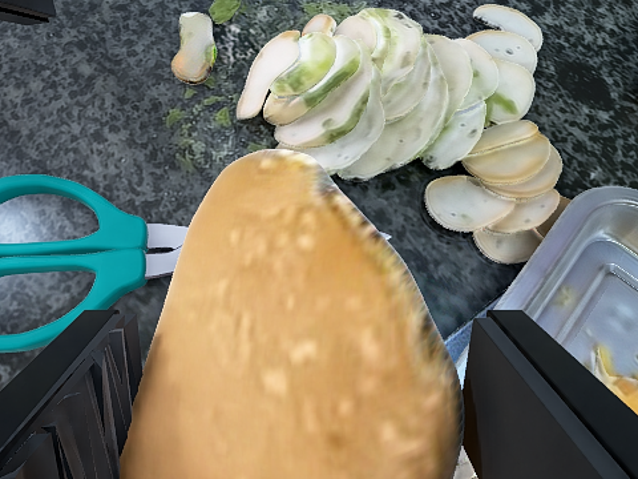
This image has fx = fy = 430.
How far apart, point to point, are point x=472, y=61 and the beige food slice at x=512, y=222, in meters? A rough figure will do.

0.11 meters.

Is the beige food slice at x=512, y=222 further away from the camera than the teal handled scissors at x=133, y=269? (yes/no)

Yes.

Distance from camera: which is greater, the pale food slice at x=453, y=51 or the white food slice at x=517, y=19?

The white food slice.

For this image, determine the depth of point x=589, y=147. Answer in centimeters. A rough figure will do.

28 centimeters.

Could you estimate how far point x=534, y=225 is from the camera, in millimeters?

243 millimeters.

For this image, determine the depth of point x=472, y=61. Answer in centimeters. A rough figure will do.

27 centimeters.

